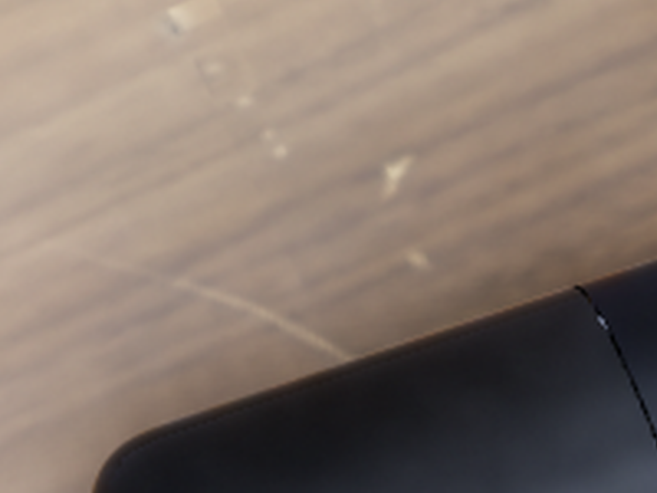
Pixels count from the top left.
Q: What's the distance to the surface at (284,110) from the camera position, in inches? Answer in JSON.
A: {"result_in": 10.2}
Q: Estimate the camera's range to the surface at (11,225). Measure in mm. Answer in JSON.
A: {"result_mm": 254}
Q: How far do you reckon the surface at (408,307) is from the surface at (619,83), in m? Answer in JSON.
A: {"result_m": 0.043}
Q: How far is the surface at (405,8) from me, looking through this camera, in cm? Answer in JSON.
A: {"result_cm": 26.4}
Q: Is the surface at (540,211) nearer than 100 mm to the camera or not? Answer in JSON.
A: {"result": false}
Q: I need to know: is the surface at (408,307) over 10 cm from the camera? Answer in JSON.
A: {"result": true}
